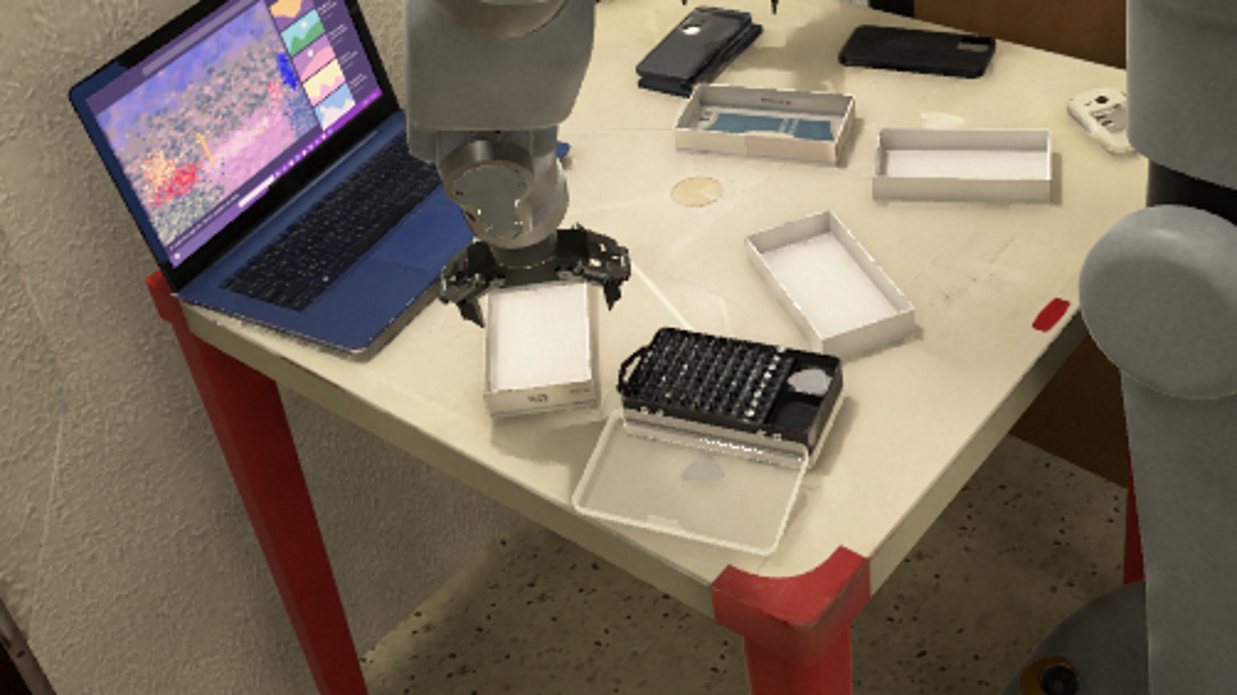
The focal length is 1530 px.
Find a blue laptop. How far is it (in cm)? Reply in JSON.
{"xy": [299, 94], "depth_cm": 152.4}
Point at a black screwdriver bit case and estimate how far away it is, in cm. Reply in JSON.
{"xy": [715, 410], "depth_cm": 118.6}
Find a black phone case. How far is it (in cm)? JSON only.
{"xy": [922, 48], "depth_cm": 161.9}
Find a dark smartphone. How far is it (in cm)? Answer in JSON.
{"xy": [701, 40], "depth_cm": 168.0}
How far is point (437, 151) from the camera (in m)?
0.955
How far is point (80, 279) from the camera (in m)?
1.524
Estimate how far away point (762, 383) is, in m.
1.187
